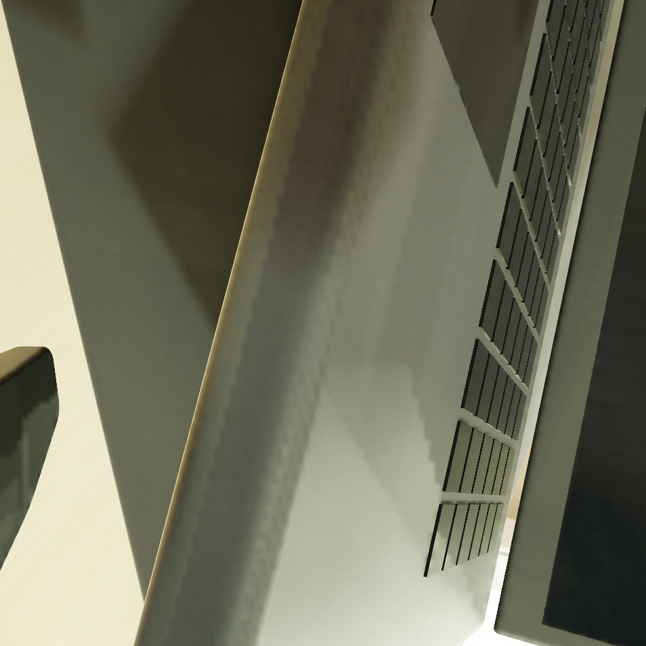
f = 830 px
camera-nearest of the spot at pixel x=643, y=92 and the spot at pixel x=311, y=498 ... The spot at pixel x=311, y=498.
farther target (the spot at pixel x=519, y=221, the spot at pixel x=221, y=416) ... The spot at pixel x=519, y=221.
est. distance the spot at pixel x=466, y=368 to the spot at pixel x=519, y=221 ... 4.8 centimetres.
viewer distance to the spot at pixel x=463, y=216 ... 15.5 centimetres.
Euclidean the spot at pixel x=643, y=92–the spot at pixel x=463, y=216 ... 20.8 centimetres.
the spot at pixel x=475, y=535 depth ... 23.5 centimetres.
